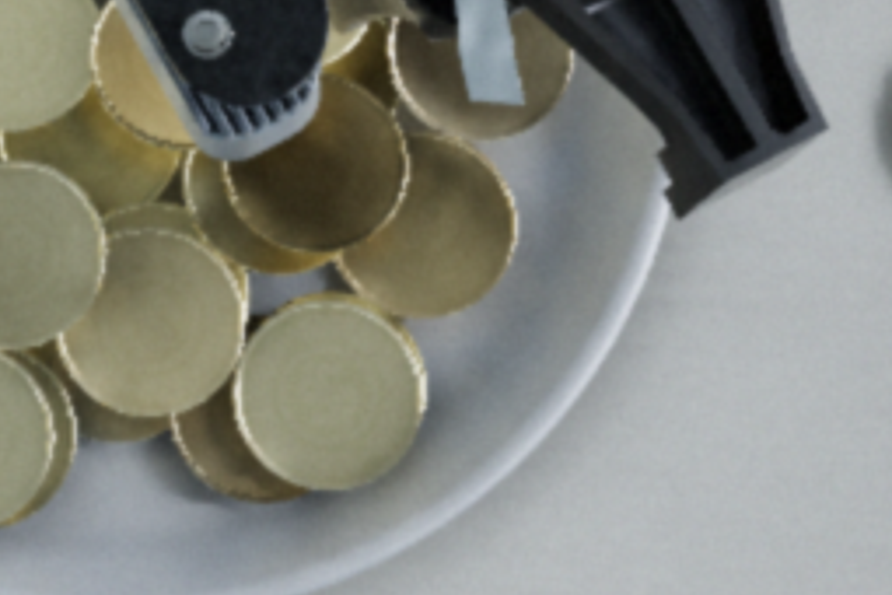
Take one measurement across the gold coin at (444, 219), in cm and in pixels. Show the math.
Actual size ≈ 3.3 cm
Endpoints: (393, 314), (480, 154)
Apparent size = √((480 - 393)² + (314 - 154)²) = 182 px
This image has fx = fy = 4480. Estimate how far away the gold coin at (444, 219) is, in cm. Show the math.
Depth = focal length · actual size / apparent size = 4480 · 3.3 / 182 = 81.2 cm
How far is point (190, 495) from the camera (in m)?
0.793
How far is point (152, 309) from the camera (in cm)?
78.9
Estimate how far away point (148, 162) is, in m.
0.795
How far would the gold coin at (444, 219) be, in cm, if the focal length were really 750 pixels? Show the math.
Depth = focal length · actual size / apparent size = 750 · 3.3 / 182 = 13.6 cm
